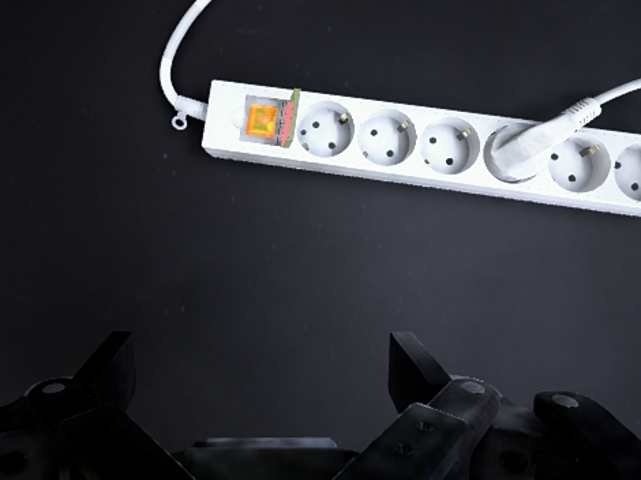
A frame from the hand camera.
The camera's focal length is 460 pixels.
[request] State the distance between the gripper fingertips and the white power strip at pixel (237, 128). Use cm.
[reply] 18.6
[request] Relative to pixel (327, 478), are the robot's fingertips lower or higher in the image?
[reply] higher
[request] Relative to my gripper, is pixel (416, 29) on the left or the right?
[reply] right
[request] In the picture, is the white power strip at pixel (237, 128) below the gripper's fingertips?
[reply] no
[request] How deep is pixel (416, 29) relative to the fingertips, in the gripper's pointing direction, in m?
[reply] 0.210
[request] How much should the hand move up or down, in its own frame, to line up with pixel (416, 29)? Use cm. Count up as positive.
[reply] 16.5
